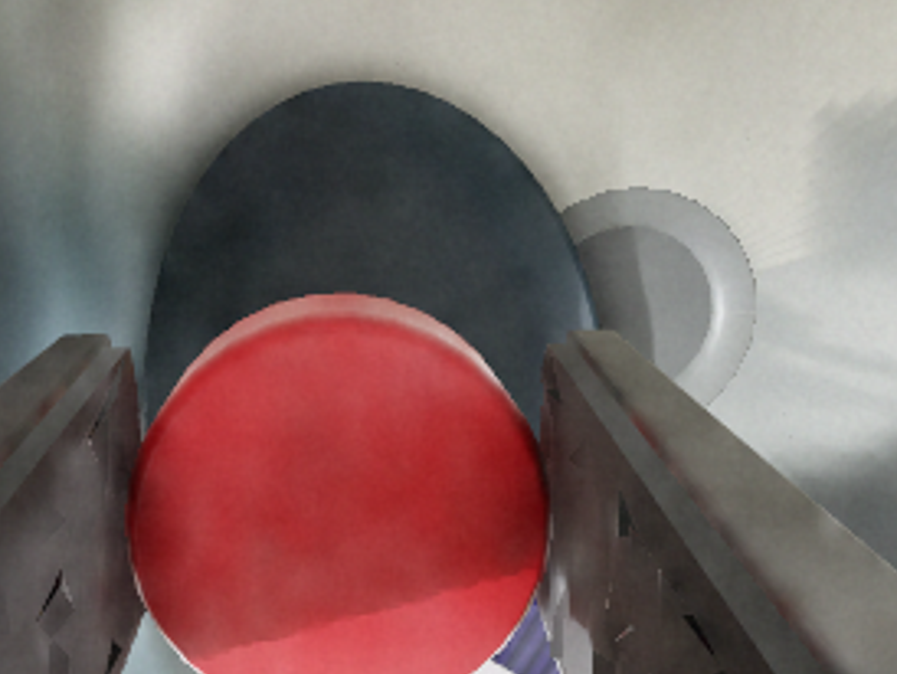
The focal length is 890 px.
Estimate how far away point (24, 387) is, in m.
0.062
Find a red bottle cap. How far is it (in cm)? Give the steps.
Pixel: (286, 469)
Endpoints: (188, 663), (487, 364)
Span in the image = √((487 − 188)² + (663 − 364)²) = 423 px
Physical span ≈ 3.3 cm
Depth = focal length × physical span / span in the image = 890 × 3.3 / 423 = 6.9 cm
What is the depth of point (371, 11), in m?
0.281
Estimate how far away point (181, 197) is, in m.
0.289
